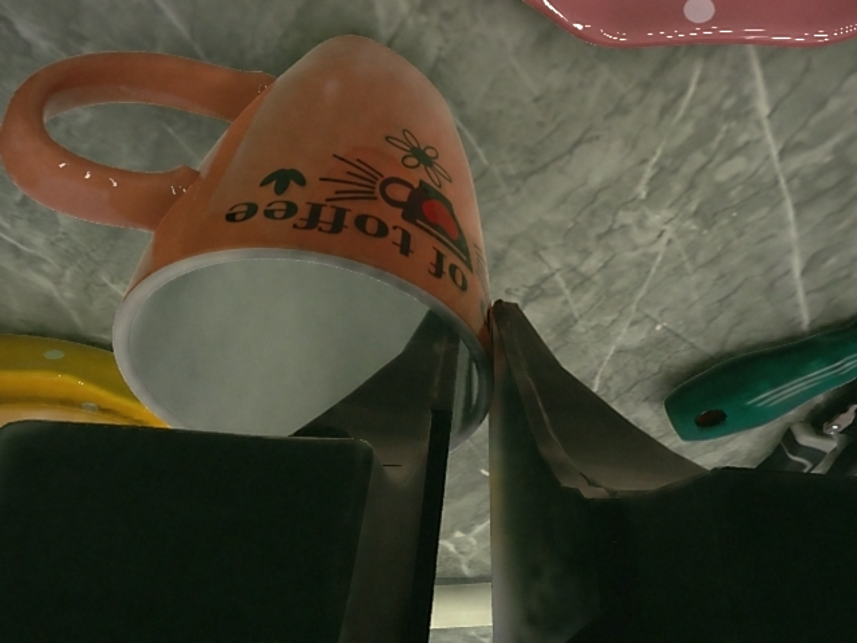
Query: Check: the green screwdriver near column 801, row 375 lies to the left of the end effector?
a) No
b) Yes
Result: a)
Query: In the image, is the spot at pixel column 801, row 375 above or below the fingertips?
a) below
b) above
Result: a)
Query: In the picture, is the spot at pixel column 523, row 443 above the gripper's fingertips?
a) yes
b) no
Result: b)
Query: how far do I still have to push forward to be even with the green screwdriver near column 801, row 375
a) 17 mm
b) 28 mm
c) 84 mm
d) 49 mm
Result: d)
